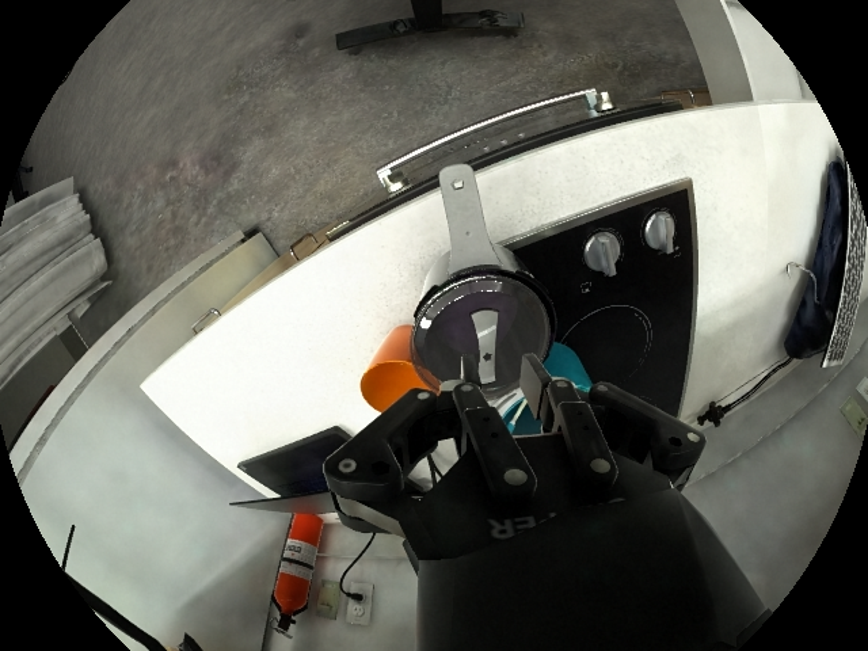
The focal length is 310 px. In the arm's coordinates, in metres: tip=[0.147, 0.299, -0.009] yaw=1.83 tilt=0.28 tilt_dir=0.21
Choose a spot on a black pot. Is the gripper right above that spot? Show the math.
Black pot: pixel (469, 229)
Where the gripper would land: (487, 322)
Offset right in the picture ≈ -0.014 m
Offset up in the picture ≈ 0.062 m
Picture right, in the arm's axes = (cos(yaw), sin(yaw)) = (cos(1.83), sin(1.83)) = (-0.256, 0.967)
Picture up, in the arm's axes = (-sin(yaw), cos(yaw)) = (-0.967, -0.256)
Move = offset right · picture right + offset up · picture up = -0.014 · (-0.256, 0.967) + 0.062 · (-0.967, -0.256) = (-0.056, -0.029) m
Goal = tip + move = (0.147, 0.299) + (-0.056, -0.029) = (0.091, 0.270) m
Length of the move = √((-0.056)² + (-0.029)²) = 0.063 m
Lined up (within 0.02 m)? 0.063 ≥ 0.02, so no
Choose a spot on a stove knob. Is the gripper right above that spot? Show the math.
Stove knob: pixel (659, 235)
Where the gripper would land: (487, 322)
Offset right in the picture ≈ 0.192 m
Offset up in the picture ≈ 0.055 m
Picture right, in the arm's axes = (cos(yaw), sin(yaw)) = (cos(1.83), sin(1.83)) = (-0.256, 0.967)
Picture up, in the arm's axes = (-sin(yaw), cos(yaw)) = (-0.967, -0.256)
Move = offset right · picture right + offset up · picture up = 0.192 · (-0.256, 0.967) + 0.055 · (-0.967, -0.256) = (-0.102, 0.172) m
Goal = tip + move = (0.147, 0.299) + (-0.102, 0.172) = (0.045, 0.471) m
Length of the move = √((-0.102)² + 0.172²) = 0.200 m
Lined up (within 0.02 m)? 0.200 ≥ 0.02, so no
